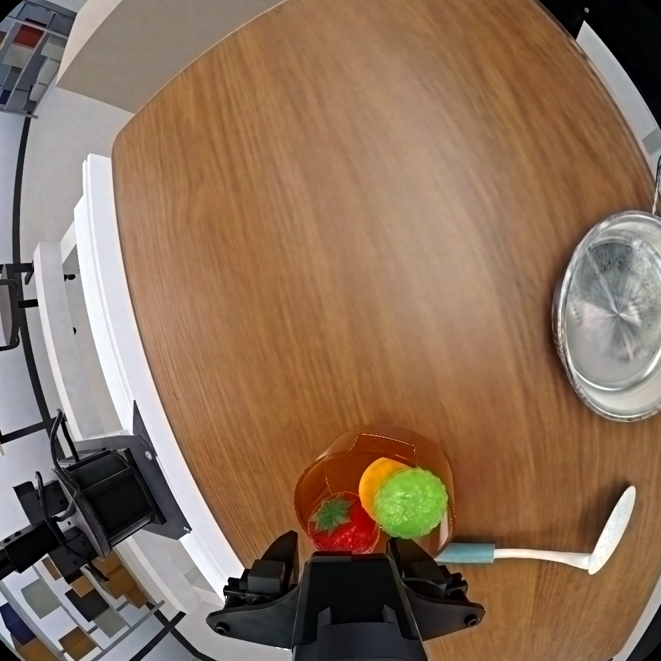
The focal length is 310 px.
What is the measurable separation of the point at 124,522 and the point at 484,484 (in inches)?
11.67

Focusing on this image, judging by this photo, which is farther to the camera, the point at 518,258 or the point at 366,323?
the point at 366,323

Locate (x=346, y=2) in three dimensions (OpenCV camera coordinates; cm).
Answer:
(1.1, -23.3, 13.3)

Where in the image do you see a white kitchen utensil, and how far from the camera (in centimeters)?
(483, 551), 13.8 centimeters

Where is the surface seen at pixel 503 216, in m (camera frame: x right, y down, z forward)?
(0.085, -0.056, 0.131)

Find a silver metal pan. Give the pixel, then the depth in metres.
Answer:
[617, 314], 0.112 metres

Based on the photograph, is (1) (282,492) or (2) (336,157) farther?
(1) (282,492)

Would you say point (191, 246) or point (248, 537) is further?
point (248, 537)

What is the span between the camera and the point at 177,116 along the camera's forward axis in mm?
194

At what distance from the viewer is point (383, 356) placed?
16.3 centimetres

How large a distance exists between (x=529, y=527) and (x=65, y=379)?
525mm

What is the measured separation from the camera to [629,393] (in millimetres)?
109

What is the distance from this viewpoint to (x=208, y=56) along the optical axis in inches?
6.98

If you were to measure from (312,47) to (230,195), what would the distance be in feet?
0.39

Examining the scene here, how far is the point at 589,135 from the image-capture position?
0.337ft

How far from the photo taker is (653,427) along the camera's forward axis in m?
0.11

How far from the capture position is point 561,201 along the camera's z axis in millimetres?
118

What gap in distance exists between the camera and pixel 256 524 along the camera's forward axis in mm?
219

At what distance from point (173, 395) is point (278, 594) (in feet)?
0.60
